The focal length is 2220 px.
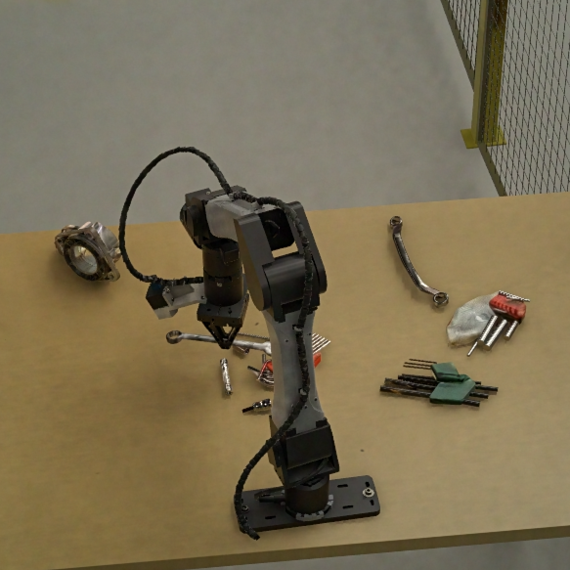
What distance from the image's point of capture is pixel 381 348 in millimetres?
3345

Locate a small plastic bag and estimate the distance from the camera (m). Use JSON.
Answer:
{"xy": [468, 317], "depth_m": 3.375}

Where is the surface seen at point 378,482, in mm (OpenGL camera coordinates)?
(133, -280, -3147)

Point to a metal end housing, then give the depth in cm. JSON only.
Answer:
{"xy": [93, 238], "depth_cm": 339.8}

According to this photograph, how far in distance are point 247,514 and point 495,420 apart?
0.405 metres

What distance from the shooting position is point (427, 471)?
3162 mm

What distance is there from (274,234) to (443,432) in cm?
48.2

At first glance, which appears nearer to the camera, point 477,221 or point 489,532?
point 489,532

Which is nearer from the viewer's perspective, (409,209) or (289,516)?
(289,516)

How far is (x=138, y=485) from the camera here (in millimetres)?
3145

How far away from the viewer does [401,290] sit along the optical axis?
11.281 feet

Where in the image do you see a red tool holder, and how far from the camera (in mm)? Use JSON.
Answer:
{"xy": [514, 307], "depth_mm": 3366}

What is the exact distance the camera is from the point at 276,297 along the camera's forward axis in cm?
288.1

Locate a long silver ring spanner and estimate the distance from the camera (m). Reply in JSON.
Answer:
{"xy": [397, 234], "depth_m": 3.504}

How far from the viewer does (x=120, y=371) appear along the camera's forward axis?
331.2 cm

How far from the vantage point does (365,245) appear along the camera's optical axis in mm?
3515

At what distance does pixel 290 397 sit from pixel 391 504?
0.255 metres

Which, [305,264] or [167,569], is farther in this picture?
[167,569]

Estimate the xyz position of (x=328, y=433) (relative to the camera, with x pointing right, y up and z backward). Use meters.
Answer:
(0.060, -0.202, -3.023)

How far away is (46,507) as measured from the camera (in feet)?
10.218

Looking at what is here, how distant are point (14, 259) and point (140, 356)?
301mm
